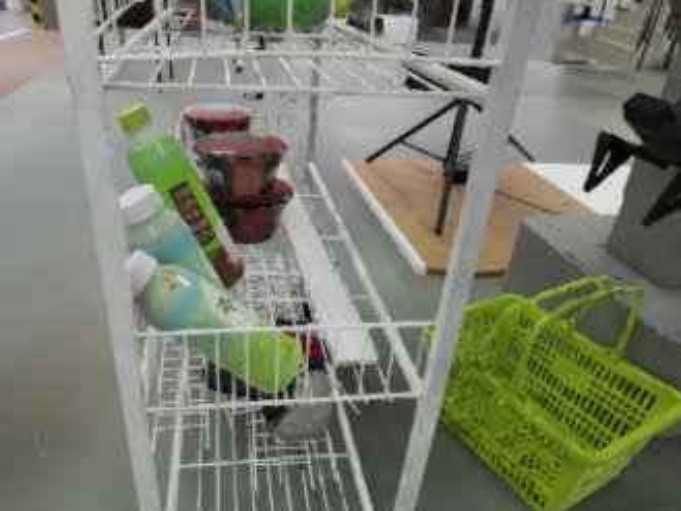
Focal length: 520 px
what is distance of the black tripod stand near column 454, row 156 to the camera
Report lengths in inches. 70.8 in
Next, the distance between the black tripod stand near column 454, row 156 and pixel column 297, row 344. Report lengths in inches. 57.6 in
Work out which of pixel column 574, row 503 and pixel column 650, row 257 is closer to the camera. pixel column 574, row 503
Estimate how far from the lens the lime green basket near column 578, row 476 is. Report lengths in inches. 29.0 in
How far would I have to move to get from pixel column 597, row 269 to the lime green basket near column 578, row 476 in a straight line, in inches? 16.9 in
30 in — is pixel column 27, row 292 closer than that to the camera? nope
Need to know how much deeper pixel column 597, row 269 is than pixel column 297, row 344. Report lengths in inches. 22.5 in
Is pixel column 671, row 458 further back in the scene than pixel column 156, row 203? yep
